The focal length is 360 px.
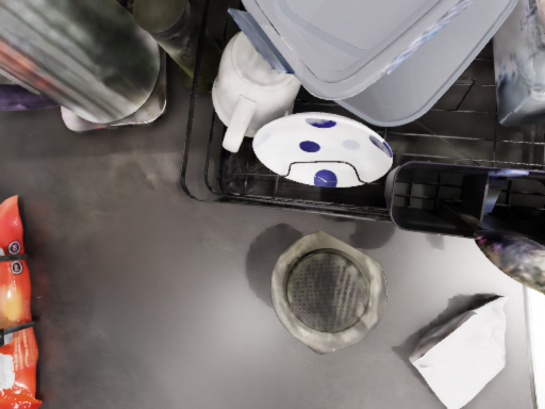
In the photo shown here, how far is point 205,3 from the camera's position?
372mm

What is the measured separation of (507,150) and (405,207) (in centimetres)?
13.3

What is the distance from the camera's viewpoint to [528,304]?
15.44 inches

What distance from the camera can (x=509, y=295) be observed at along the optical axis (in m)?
0.399

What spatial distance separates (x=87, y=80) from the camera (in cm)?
40.7

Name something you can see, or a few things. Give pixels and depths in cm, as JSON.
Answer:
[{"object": "white tissue", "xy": [464, 354], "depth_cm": 38.2}, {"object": "silver utensil", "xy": [525, 264], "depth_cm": 21.7}]

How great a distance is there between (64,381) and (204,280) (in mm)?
247

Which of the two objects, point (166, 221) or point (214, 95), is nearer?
point (214, 95)

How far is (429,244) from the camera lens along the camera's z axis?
1.379 ft

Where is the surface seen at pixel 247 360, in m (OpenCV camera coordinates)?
(-0.031, 0.195, 0.450)

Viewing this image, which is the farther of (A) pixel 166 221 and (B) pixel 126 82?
(A) pixel 166 221

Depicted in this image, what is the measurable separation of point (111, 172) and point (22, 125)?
17.5 centimetres

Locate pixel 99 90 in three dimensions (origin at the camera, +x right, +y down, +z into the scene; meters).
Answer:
(-0.205, -0.136, 0.427)

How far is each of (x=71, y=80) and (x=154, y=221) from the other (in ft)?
0.641

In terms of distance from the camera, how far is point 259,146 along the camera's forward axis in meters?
0.371

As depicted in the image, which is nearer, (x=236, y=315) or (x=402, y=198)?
(x=402, y=198)

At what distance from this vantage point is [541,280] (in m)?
0.207

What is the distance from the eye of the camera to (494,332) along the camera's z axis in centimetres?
39.0
